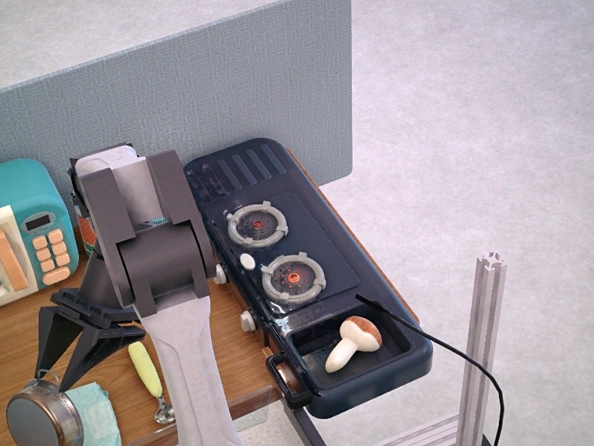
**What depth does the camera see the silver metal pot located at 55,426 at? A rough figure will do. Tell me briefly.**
4ft.

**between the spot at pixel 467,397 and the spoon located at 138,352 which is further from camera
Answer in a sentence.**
The spoon located at 138,352 is the more distant one.

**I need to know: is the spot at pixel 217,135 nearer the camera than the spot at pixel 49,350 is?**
no

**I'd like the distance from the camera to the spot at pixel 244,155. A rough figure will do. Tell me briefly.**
Roughly 5ft from the viewpoint.

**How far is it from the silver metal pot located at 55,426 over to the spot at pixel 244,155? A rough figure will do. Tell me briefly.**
2ft or so.

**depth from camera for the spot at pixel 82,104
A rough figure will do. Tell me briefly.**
Estimated at 5ft.

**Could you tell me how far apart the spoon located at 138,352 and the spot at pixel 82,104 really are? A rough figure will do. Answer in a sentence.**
I get 1ft.

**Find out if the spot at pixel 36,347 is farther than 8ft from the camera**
no

